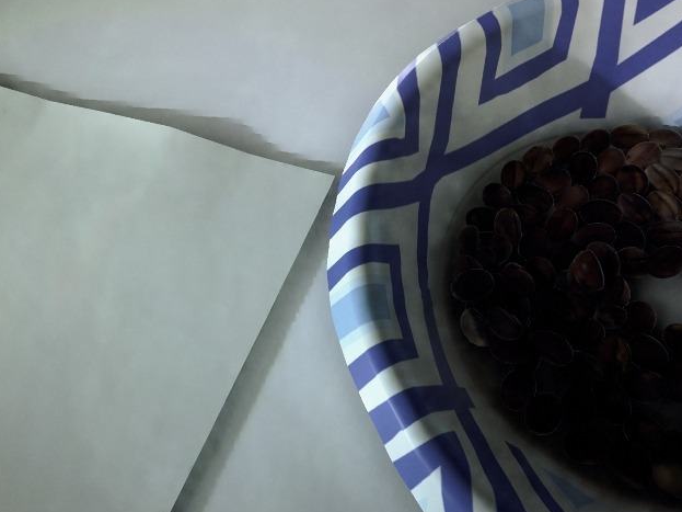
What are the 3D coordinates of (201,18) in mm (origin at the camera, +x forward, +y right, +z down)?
(197, -57, -98)

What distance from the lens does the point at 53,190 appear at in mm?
165

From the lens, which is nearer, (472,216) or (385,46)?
(472,216)

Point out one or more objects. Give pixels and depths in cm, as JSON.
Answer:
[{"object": "coffee bean", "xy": [681, 379], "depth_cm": 10.3}]

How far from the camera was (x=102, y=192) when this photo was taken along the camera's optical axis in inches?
6.31

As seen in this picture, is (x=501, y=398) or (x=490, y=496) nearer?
(x=490, y=496)

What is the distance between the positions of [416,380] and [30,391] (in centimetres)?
11.3

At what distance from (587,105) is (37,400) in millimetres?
176

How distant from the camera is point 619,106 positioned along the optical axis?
135 millimetres

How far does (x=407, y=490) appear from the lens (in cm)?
11.1

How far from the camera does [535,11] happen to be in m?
0.120

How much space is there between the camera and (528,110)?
135mm

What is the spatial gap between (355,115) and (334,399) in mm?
93

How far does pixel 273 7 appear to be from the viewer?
0.192 meters

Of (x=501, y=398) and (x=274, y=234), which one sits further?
(x=274, y=234)

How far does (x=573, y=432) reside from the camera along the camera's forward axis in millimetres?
103

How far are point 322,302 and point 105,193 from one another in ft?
0.279

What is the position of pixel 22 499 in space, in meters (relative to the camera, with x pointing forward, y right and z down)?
(0.122, -0.082, 0.062)
